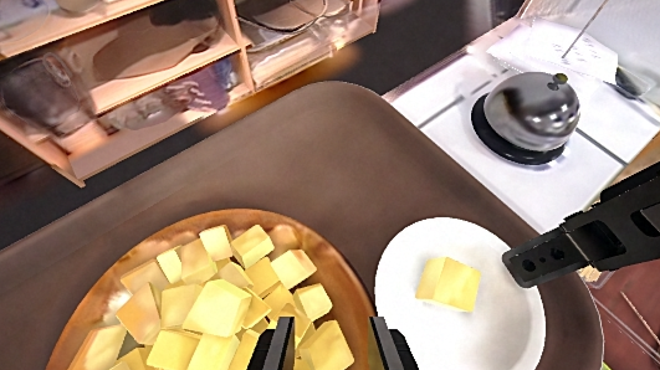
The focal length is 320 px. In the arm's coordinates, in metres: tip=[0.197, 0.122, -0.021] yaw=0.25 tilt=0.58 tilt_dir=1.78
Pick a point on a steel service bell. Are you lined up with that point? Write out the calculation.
Steel service bell: at (531, 127)
Spot straight below the gripper: (328, 345)
Gap right in the image ≈ 0.178 m
Gap up in the image ≈ 0.164 m
Image right, in the arm's axes = (cos(yaw), sin(yaw)) = (cos(0.25), sin(0.25)) = (0.969, 0.247)
Image up, in the arm's axes = (-sin(yaw), cos(yaw)) = (-0.247, 0.969)
Move = gap right × image right + gap up × image up = 0.178 × (0.969, 0.247) + 0.164 × (-0.247, 0.969) = (0.132, 0.203) m
Goal = tip + move = (0.197, 0.122) + (0.132, 0.203) = (0.329, 0.325) m
Distance to move = √(0.132² + 0.203²) = 0.242 m
Lined up (within 0.02 m)? 0.242 ≥ 0.02, so no
